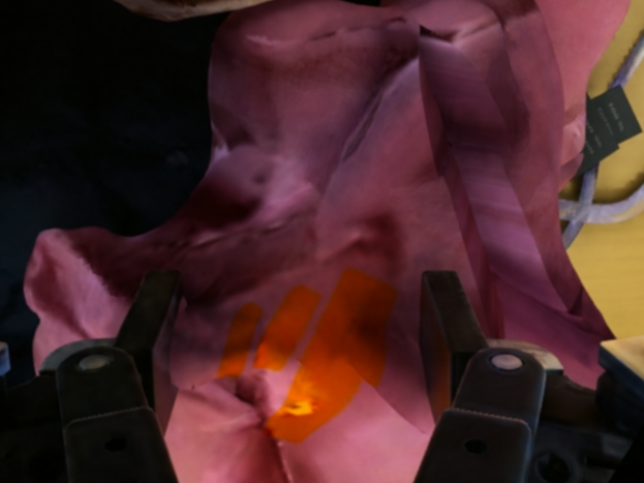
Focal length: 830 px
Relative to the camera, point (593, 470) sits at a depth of 12.6 centimetres.
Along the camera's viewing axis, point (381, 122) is 18.7 centimetres out.
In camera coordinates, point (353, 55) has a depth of 20.1 centimetres.
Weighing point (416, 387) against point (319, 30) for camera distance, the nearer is point (416, 387).
